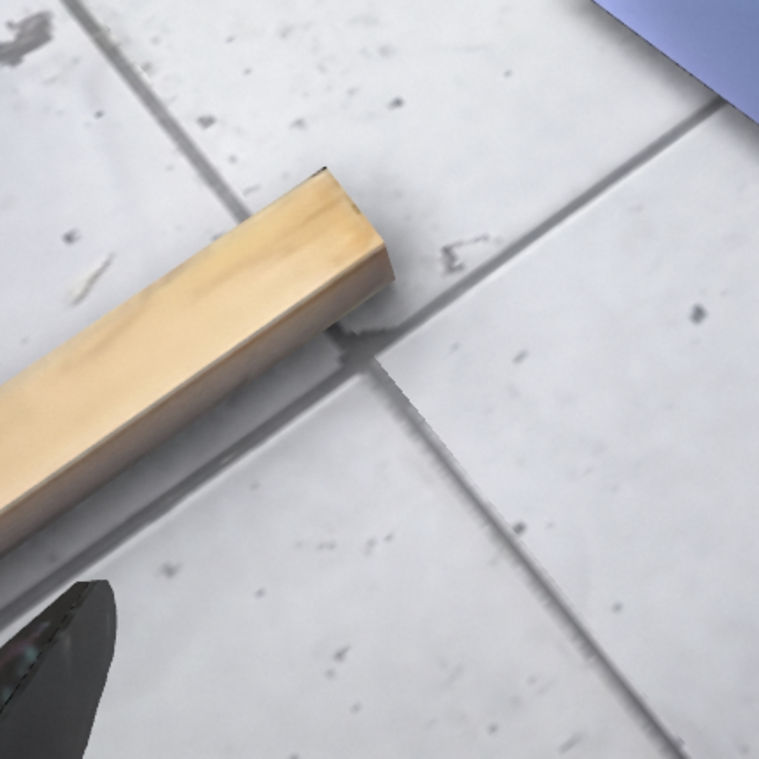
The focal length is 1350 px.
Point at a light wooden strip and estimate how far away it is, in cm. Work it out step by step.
Position in the image: (146, 369)
Edge pixels: (49, 351), (131, 467)
Span in pixels = √((131 - 49)² + (467 - 351)²) = 142 px
Physical span ≈ 3.7 cm
Distance = focal length · physical span / span in pixels = 1350 · 3.7 / 142 = 35.2 cm
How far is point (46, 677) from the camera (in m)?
0.10
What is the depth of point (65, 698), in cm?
10.6
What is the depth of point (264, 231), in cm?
35.3
